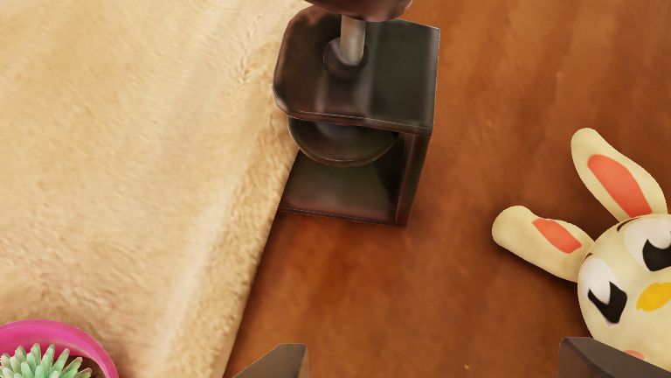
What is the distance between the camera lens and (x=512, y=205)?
0.303 metres

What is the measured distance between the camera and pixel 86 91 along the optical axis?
318 mm

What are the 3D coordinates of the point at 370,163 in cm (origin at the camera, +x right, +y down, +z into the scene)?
(1.5, -1.1, 30.9)

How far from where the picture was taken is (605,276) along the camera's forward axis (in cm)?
24.5

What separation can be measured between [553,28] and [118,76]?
8.25 inches

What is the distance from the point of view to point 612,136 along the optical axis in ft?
1.056

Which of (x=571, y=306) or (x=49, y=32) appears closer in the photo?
(x=571, y=306)

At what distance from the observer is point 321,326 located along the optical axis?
0.274 m

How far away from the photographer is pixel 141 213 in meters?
0.268

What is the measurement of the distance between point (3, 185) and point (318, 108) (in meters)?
0.144

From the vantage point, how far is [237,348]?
26.9 cm

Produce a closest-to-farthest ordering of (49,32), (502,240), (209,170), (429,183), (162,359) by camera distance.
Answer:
(162,359), (209,170), (502,240), (429,183), (49,32)

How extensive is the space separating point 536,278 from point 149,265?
14.9cm

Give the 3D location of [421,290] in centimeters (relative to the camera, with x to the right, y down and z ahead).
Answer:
(3.4, 4.0, 28.2)

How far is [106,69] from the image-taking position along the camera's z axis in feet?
1.064

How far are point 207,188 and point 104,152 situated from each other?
6.2 centimetres

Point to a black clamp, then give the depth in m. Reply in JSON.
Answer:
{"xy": [349, 67], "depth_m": 0.242}

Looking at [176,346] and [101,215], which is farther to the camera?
[101,215]
